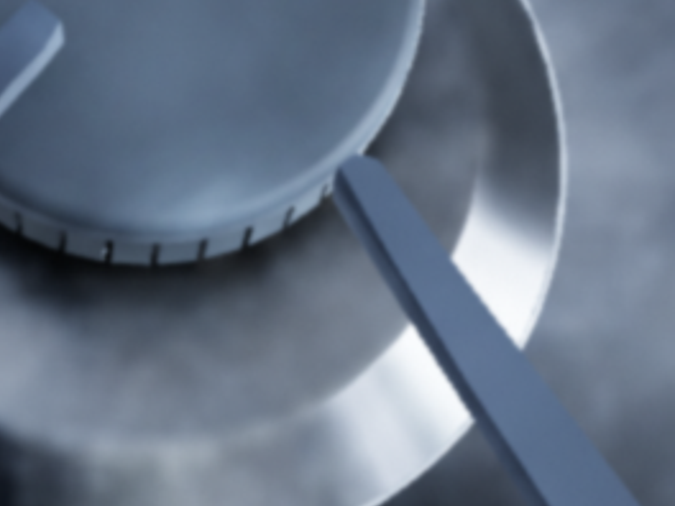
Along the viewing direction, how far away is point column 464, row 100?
32.4 centimeters

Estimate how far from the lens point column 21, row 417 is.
30.1 centimeters

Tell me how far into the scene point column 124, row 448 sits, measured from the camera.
30.2 centimeters

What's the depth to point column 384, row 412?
31.3 centimeters

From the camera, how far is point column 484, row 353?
24.6 centimeters

